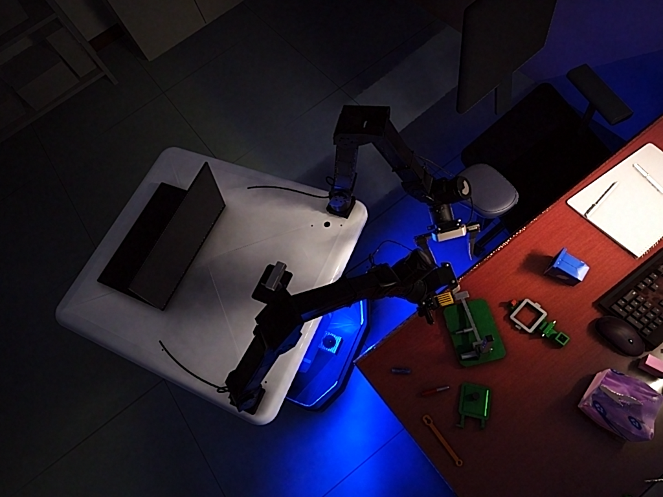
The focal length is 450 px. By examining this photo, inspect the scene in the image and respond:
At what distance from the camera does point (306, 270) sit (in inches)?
51.28

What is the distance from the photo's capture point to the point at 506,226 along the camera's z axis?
1.566m

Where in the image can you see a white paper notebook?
[627, 206]

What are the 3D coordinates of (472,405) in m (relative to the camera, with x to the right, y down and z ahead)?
(0.326, 0.361, 1.045)

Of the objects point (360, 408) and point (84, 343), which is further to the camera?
point (84, 343)

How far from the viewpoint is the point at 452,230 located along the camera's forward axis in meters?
1.090

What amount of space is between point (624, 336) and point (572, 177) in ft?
2.377

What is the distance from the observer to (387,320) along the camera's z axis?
6.427 feet

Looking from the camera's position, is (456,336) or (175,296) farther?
(175,296)

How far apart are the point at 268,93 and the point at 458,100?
1429 millimetres

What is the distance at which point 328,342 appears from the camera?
175.5cm

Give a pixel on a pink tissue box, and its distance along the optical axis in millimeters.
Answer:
(634, 420), 926 millimeters

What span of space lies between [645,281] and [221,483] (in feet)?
5.345

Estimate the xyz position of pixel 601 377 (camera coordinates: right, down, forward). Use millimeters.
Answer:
(587, 281, 989)

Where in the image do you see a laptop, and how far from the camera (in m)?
[173,226], 1.170 m

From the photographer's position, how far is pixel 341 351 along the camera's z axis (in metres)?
1.803

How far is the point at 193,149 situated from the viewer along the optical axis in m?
2.592

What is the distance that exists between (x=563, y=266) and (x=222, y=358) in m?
0.906

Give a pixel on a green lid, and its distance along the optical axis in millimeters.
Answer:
[469, 400], 1051 millimeters

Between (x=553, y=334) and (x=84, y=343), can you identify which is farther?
(x=84, y=343)

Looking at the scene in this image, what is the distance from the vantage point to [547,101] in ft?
5.668
